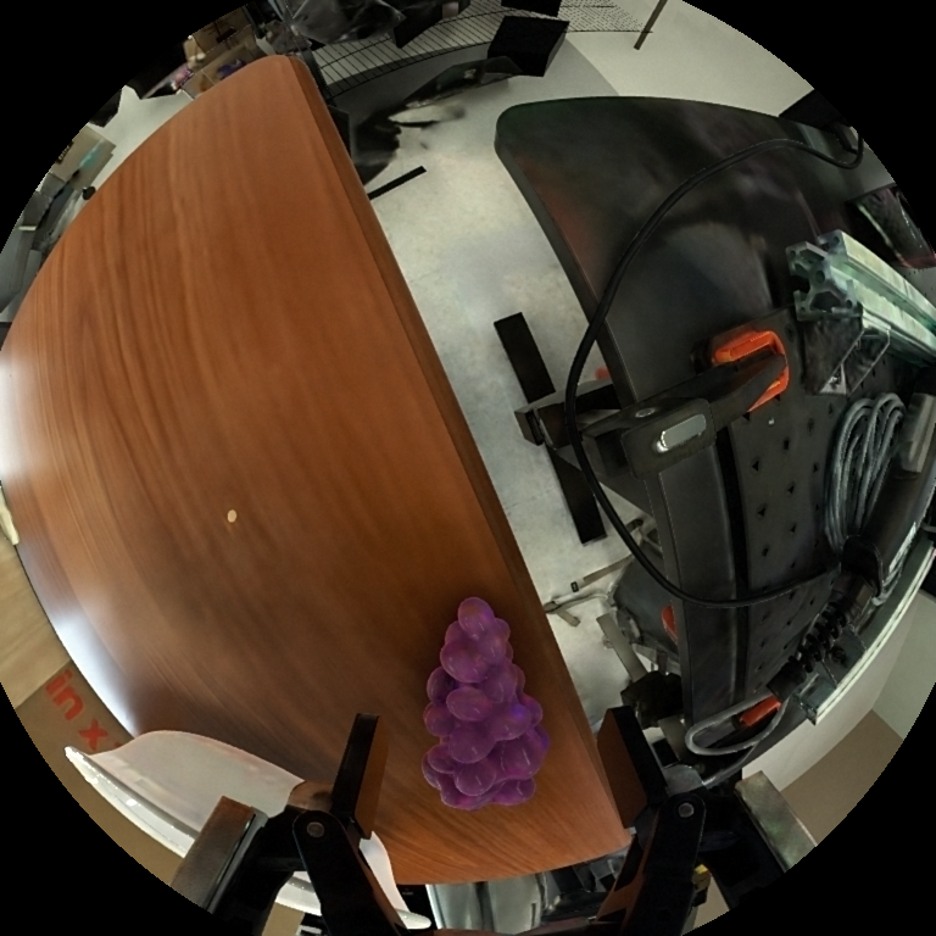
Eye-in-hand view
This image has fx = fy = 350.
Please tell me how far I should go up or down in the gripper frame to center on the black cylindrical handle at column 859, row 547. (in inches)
1.5 in up
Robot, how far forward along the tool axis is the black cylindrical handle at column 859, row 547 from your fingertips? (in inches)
0.4 in
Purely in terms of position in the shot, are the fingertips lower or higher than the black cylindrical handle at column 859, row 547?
lower
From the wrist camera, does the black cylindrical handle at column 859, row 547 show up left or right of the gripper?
right
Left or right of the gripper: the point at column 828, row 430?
right
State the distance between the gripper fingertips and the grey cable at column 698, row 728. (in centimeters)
16.1 cm
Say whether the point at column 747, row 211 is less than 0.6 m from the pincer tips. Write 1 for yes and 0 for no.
1
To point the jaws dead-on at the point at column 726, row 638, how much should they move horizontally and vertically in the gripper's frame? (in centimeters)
15.1 cm to the right, 3.5 cm down
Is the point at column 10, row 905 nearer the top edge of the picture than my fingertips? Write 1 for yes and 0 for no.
0
